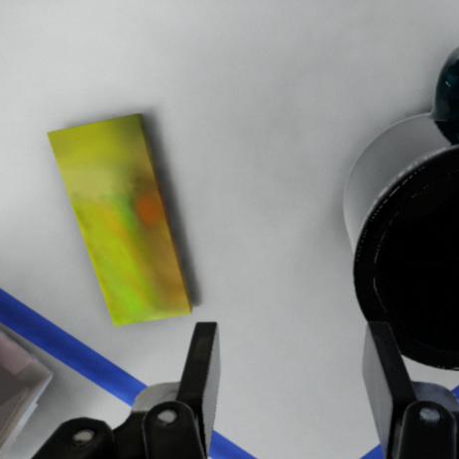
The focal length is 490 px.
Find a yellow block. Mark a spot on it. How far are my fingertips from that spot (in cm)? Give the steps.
Where the fingertips would meet: at (290, 340), depth: about 16.7 cm
Yellow block: at (118, 224), depth: about 28.3 cm
Ahead = object depth - fingertip depth = 28.3 - 16.7 = 11.6 cm
Right of the fingertips: about -9.4 cm
Down from the fingertips: about -4.3 cm
Distance = sqrt(ahead^2 + right^2 + down^2) = sqrt(11.6^2 + (-9.4)^2 + (-4.3)^2) = 15.5 cm
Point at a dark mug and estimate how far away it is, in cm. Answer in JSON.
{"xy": [439, 266], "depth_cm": 28.5}
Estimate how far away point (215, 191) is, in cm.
28.8
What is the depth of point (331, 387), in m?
0.34
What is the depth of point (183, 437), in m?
0.11
